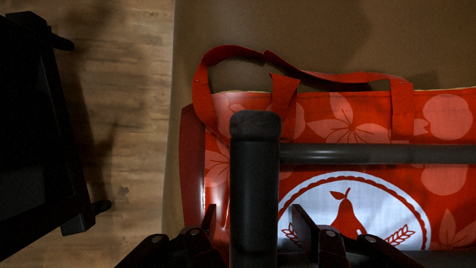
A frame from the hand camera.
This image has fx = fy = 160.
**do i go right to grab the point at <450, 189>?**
Yes

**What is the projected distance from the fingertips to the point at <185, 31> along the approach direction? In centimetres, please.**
Roughly 4.8 cm

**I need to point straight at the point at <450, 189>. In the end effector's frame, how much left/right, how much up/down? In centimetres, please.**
18.3 cm to the right; 1.7 cm up

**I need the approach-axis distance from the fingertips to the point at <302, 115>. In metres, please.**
Roughly 0.016 m

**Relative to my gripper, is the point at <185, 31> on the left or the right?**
Left

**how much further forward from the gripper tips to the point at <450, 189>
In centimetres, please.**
Roughly 0.9 cm

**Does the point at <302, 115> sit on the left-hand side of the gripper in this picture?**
No

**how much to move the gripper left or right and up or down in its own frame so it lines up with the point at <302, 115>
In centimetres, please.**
4.9 cm to the right; 8.5 cm up

